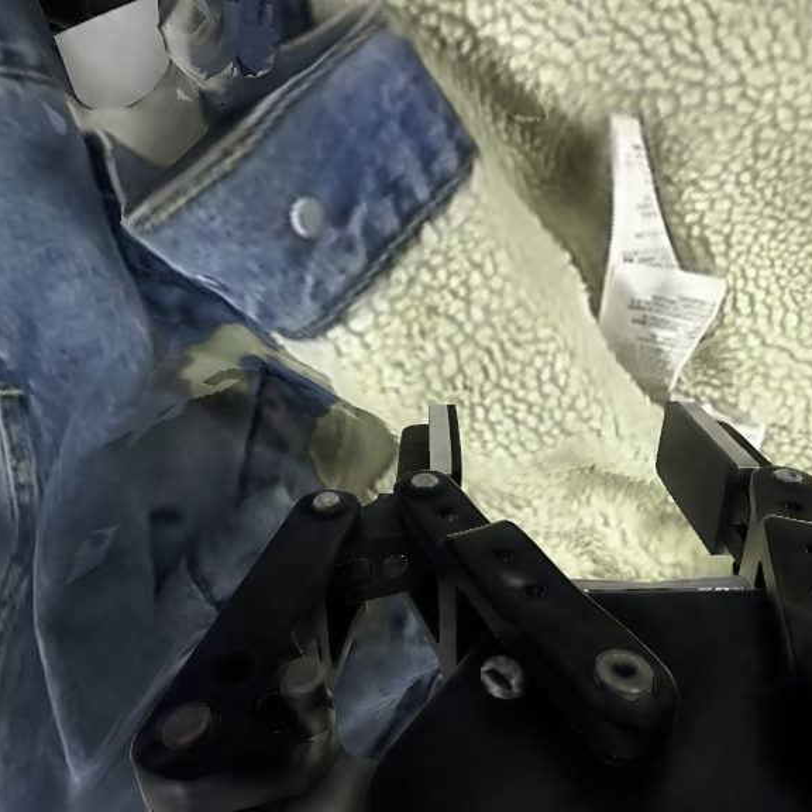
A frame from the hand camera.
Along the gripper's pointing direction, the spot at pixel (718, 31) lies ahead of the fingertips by 1.7in.
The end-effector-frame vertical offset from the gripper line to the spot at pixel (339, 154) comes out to 2.7in up.
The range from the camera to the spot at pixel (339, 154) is 6.0in.
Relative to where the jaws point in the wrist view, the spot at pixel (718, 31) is 3.9in up.
